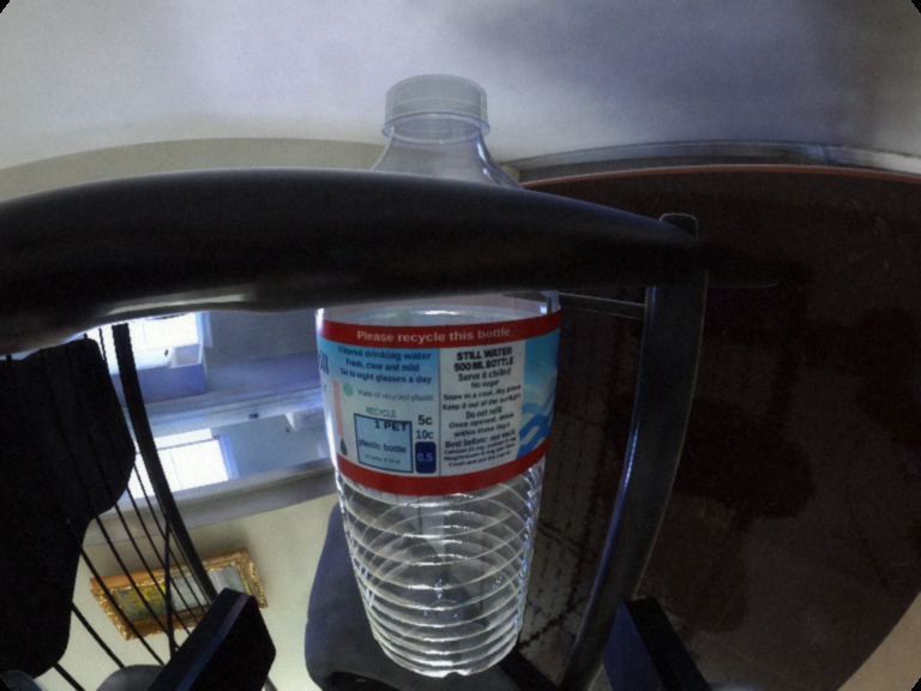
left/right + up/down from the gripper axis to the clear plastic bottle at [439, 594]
It's 0.1 cm to the left and 1.1 cm down.
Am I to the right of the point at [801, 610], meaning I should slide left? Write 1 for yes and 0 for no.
0
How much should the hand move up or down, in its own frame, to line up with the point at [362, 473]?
2.7 cm up in the tool frame.
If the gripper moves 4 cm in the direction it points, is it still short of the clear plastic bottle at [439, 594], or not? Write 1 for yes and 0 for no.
0
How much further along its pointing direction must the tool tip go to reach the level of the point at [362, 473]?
About 1.8 cm along the axis.
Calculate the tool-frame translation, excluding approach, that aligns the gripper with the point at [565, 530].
In gripper coordinates, pointing the fingers straight at the point at [565, 530] calls for a shift of 9.8 cm to the right and 13.5 cm down.
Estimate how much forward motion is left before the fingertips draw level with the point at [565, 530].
About 22.6 cm, forward only.
